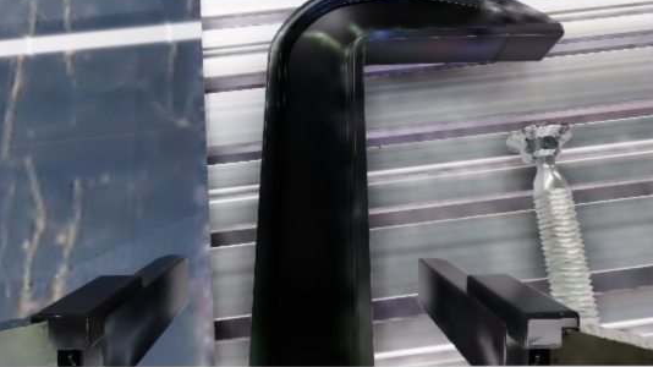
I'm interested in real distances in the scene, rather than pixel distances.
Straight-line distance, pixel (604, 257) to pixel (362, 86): 13.1cm.
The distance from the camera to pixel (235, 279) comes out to 15.6cm.
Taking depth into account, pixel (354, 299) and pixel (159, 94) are 13.7cm apart.
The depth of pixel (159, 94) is 18.0cm.
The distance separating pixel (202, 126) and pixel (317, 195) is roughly 6.9cm.
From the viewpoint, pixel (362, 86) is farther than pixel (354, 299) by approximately 2.2cm.
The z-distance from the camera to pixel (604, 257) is 16.5cm.
